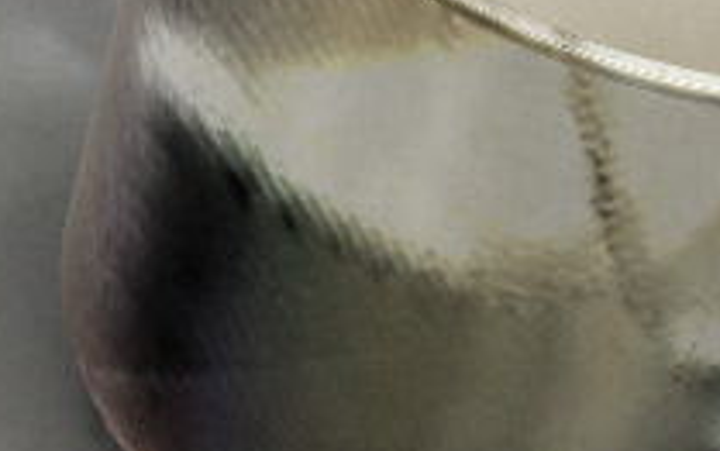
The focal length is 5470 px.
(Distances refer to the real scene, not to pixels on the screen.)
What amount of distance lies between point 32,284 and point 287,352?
0.053 metres

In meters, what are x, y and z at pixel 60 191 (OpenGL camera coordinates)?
(-0.030, 0.003, -0.546)

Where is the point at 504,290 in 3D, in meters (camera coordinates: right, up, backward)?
(0.013, -0.006, -0.474)

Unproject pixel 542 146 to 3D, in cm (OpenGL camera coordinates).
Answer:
(1.5, 0.7, -46.3)

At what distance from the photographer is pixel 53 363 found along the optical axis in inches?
20.78

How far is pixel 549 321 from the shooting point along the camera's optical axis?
1.558 feet

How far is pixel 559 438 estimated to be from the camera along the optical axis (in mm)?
484

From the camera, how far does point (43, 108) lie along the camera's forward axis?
55.5 cm

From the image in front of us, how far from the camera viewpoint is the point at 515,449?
19.11 inches

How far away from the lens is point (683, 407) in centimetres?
48.2

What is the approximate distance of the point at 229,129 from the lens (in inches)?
19.05

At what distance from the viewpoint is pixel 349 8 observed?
46.5cm

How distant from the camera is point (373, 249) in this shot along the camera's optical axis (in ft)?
1.565
